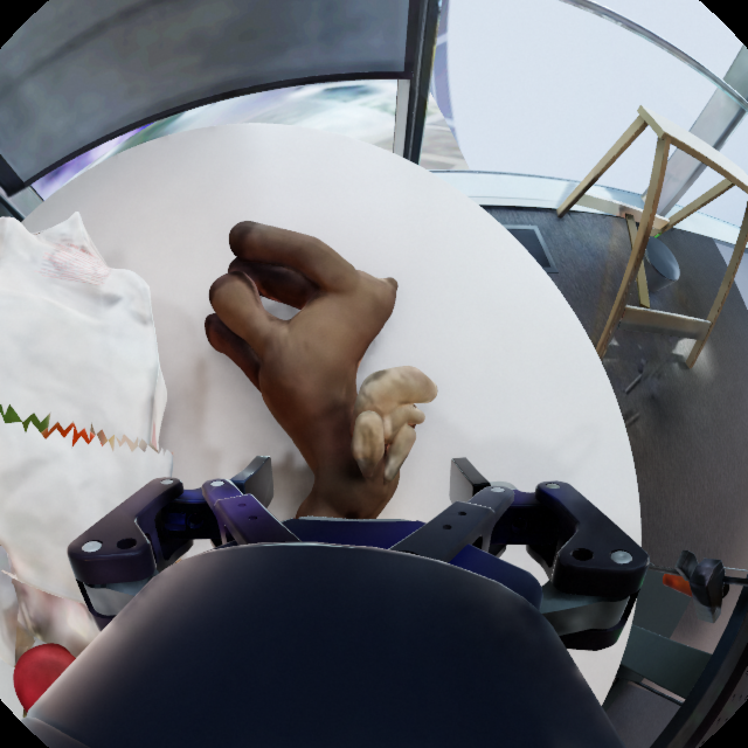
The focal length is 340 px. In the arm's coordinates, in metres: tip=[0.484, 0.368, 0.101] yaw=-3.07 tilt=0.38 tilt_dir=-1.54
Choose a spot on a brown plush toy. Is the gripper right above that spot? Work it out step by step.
Brown plush toy: pixel (306, 271)
Spot straight below the gripper: (362, 473)
Offset right in the image: about -0.033 m
Offset up in the image: about 0.113 m
Image right, in the arm's axes = (cos(yaw), sin(yaw)) = (cos(-3.07), sin(-3.07)) = (-0.997, -0.072)
Image up, in the arm's axes = (-sin(yaw), cos(yaw)) = (0.072, -0.997)
Move = offset right * image right + offset up * image up = -0.033 * (-0.997, -0.072) + 0.113 * (0.072, -0.997) = (0.041, -0.110) m
New position = tip + move = (0.484, 0.368) + (0.041, -0.110) = (0.525, 0.258) m
Length of the move = sqrt(0.041^2 + (-0.110)^2) = 0.117 m
Lined up (within 0.02 m)? 0.117 >= 0.02, so no
